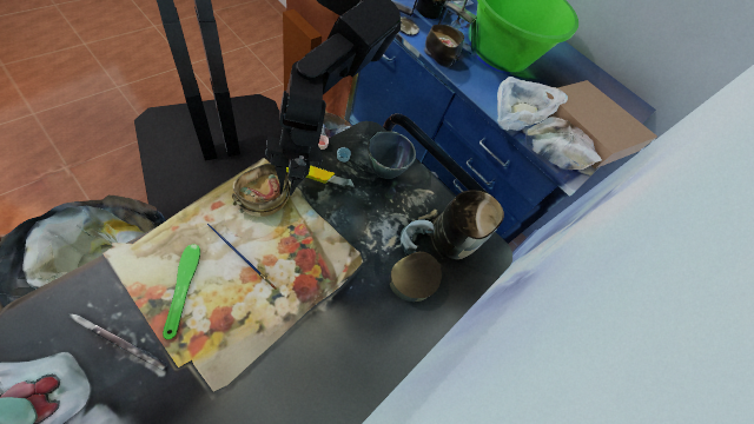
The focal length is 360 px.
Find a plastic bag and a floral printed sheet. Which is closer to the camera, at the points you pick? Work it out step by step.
Plastic bag: at (569, 147), depth ≈ 96.1 cm
Floral printed sheet: at (243, 329), depth ≈ 62.1 cm
Depths: 62.1 < 96.1
Closer to the camera: floral printed sheet
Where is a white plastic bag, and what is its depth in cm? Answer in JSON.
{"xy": [65, 364], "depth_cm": 53.8}
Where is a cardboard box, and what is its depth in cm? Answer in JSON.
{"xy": [612, 132], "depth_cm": 101.6}
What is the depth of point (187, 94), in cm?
121.9
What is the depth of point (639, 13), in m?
1.150
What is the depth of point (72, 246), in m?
1.036
